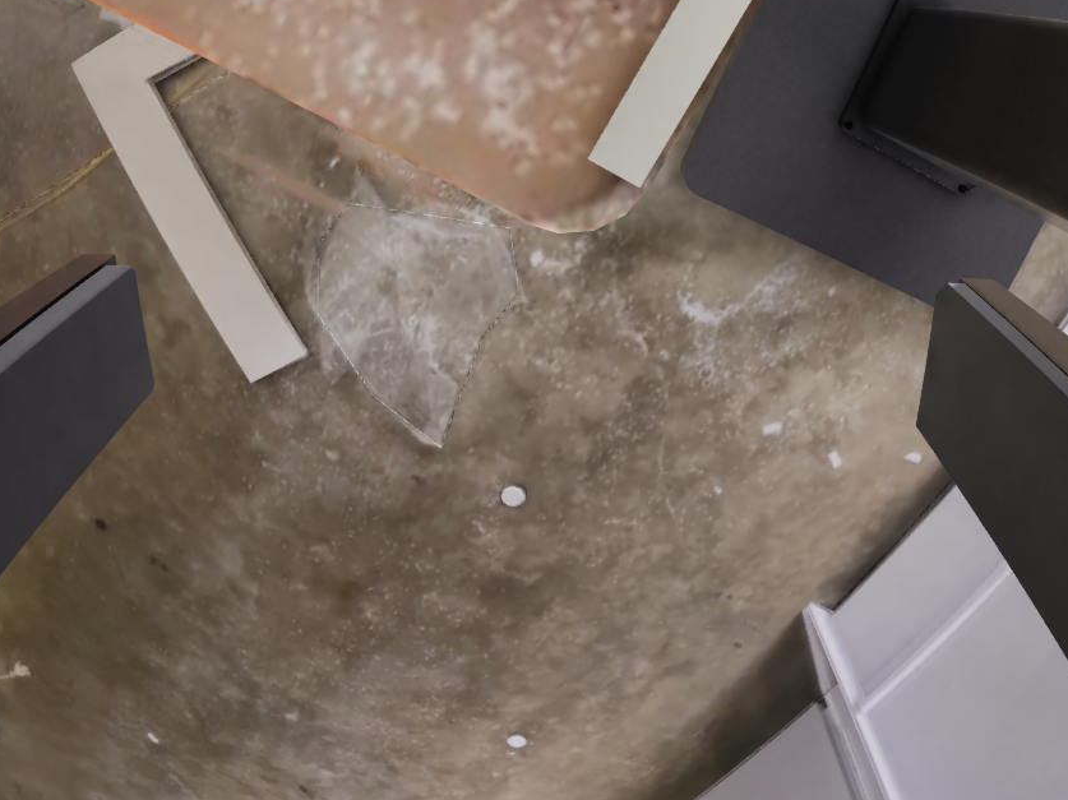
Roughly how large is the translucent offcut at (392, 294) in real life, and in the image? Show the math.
True span: about 23.1 cm
Edge pixels: (317, 256), (482, 341)
Span in the image = sqrt((482 - 317)^2 + (341 - 256)^2) = 186 px
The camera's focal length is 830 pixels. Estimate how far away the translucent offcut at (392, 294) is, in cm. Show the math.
Depth = focal length * true span / span in the image = 830 * 23.1 / 186 = 103.1 cm
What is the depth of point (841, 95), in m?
0.910
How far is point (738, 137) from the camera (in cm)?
92.6
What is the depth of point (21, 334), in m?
0.060
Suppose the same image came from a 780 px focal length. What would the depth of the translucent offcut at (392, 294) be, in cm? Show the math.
Depth = focal length * true span / span in the image = 780 * 23.1 / 186 = 96.9 cm
